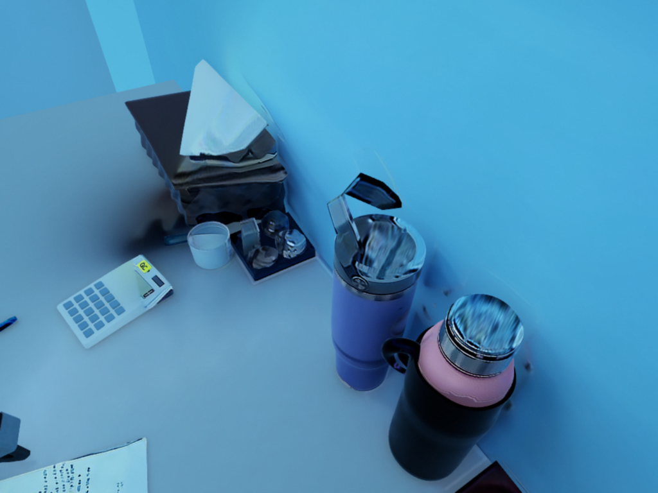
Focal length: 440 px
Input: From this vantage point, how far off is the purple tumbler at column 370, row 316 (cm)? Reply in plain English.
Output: Relative to the camera, the purple tumbler at column 370, row 316 sits at a depth of 44.0 cm.
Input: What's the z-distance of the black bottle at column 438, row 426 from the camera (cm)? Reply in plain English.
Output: The depth at the black bottle at column 438, row 426 is 40.0 cm.
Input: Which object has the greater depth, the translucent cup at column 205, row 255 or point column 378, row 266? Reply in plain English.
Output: Between the translucent cup at column 205, row 255 and point column 378, row 266, the object deeper in the scene is the translucent cup at column 205, row 255.
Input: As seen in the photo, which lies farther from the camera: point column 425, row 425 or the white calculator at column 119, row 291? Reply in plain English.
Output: Checking point column 425, row 425 against the white calculator at column 119, row 291, the farther from the camera turns out to be the white calculator at column 119, row 291.
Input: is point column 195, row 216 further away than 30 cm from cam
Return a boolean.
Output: true
